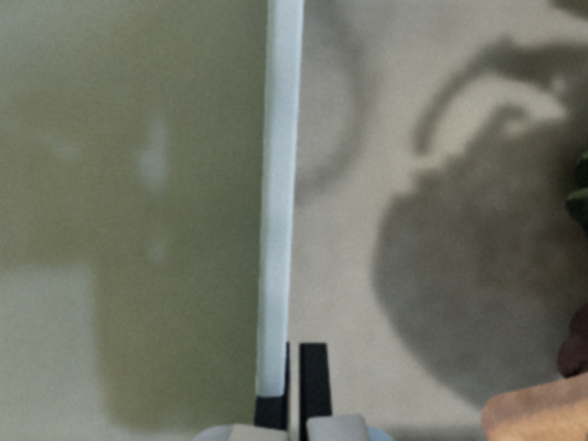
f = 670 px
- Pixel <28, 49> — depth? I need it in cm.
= 25.8
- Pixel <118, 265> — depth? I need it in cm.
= 29.5
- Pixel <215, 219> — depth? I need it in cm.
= 29.2
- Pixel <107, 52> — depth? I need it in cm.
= 26.2
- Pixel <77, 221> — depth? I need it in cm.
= 28.6
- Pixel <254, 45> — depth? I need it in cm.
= 26.6
